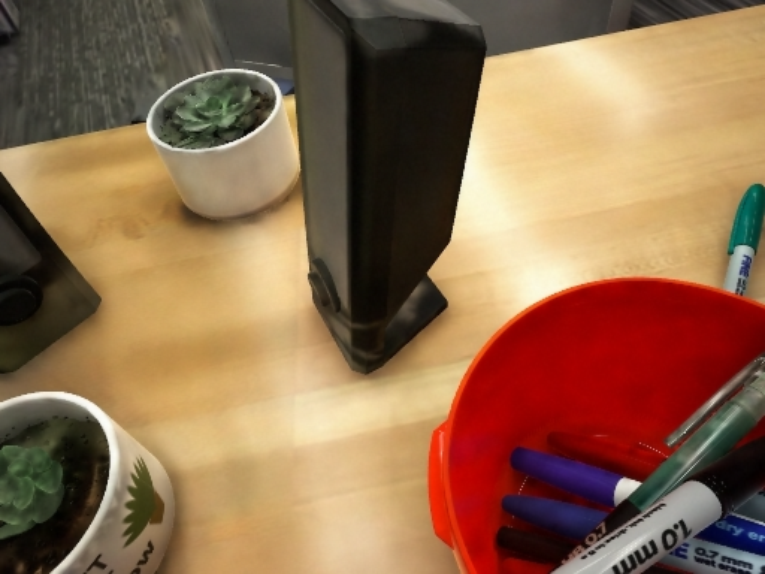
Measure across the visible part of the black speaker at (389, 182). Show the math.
Actual span ≈ 6.8 cm
Opposite edges: (301, 189), (463, 177)
Apparent span = √((463 - 301)² + (189 - 177)²) = 162 px
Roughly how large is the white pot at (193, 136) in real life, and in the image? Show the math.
Actual span ≈ 9.6 cm
Opposite edges: (196, 76), (264, 212)
Apparent span = √((264 - 196)² + (212 - 76)²) = 152 px
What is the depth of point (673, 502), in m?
0.16
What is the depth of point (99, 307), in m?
0.32
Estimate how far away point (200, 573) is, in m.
0.23
